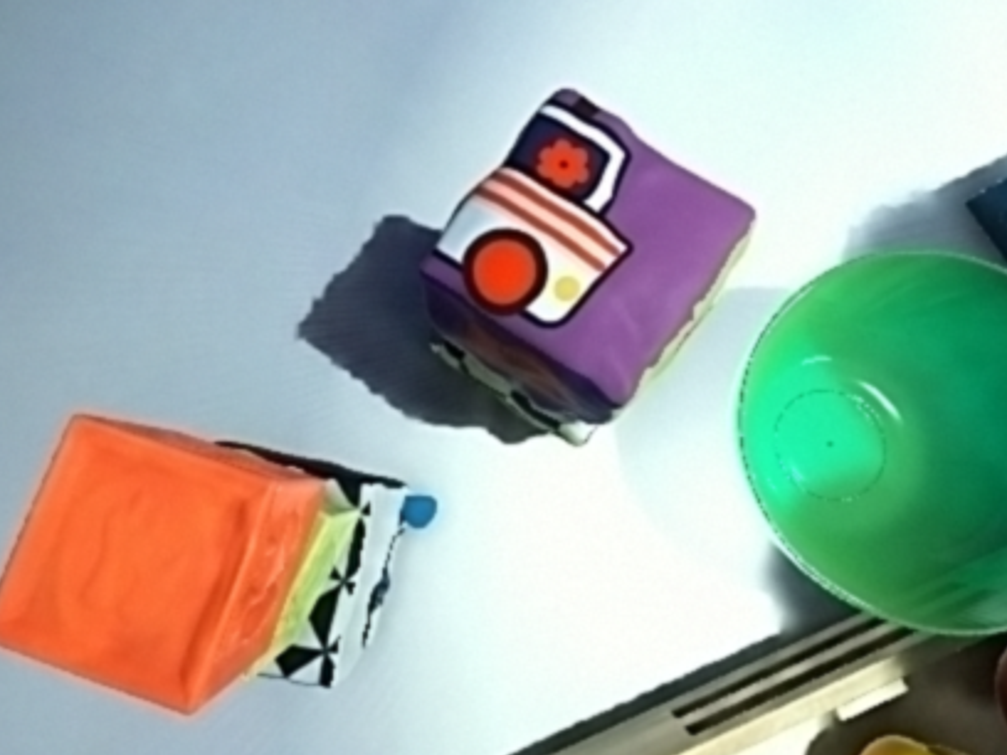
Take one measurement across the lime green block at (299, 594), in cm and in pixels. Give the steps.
True size ≈ 6.0 cm
Endpoints: (270, 660), (343, 501)
Size in the image = sqrt((343 - 270)^2 + (660 - 501)^2) = 175 px
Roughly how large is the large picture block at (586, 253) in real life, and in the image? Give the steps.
True size ≈ 9.1 cm
Endpoints: (497, 374), (661, 153)
Size in the image = sqrt((661 - 497)^2 + (374 - 153)^2) = 275 px
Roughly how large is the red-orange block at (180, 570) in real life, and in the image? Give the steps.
True size ≈ 7.5 cm
Endpoints: (27, 515), (283, 607)
Size in the image = sqrt((283 - 27)^2 + (607 - 515)^2) = 272 px
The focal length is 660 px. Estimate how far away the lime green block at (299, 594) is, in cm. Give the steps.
Distance from the camera = focal length * true size / size in the image = 660 * 6.0 / 175 = 22.6 cm
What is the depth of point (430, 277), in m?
0.200
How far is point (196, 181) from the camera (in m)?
0.380
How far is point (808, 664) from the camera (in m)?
0.293
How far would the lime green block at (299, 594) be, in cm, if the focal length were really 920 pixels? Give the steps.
Distance from the camera = focal length * true size / size in the image = 920 * 6.0 / 175 = 31.5 cm
